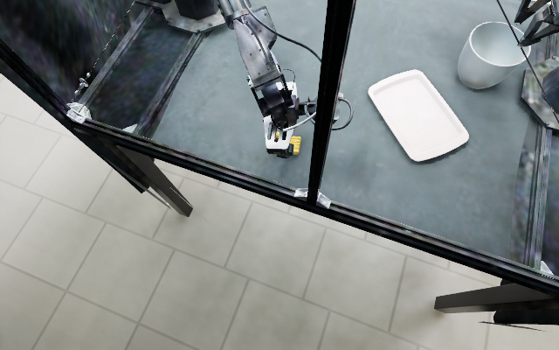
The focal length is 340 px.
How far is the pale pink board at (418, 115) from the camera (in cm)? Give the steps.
Real span ~ 22.5 cm
Opposite edges: (392, 76), (444, 153)
Span in pixels = sqrt((444 - 392)**2 + (153 - 76)**2) = 93 px
Distance = focal length * real span / span in pixels = 340 * 22.5 / 93 = 82.3 cm
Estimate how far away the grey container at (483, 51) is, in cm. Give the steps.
Real span ~ 12.9 cm
Opposite edges: (473, 29), (499, 82)
Span in pixels = sqrt((499 - 473)**2 + (82 - 29)**2) = 59 px
Distance = focal length * real span / span in pixels = 340 * 12.9 / 59 = 74.3 cm
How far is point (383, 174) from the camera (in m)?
0.737
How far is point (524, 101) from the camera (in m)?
0.766
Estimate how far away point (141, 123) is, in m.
0.796
